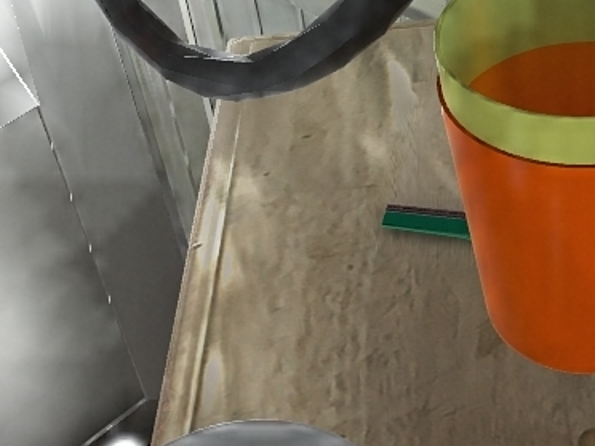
At what distance from the camera does point [7, 51] appear? Report lengths in metres. -> 1.3
From where this photo was taken, how far away is point [202, 294]? Report lengths in metres. -> 0.6
Please tell me the depth of point [407, 293] as seen from the camera. Report lengths in metres. -> 0.5
depth of point [493, 71]
Report lengths in metres. -> 0.3
whether point [135, 366] is farther from the viewer than point [120, 48] -> yes
Quick check: how far is point [493, 71] from point [120, 48]? Report lengths in metres. -> 1.0
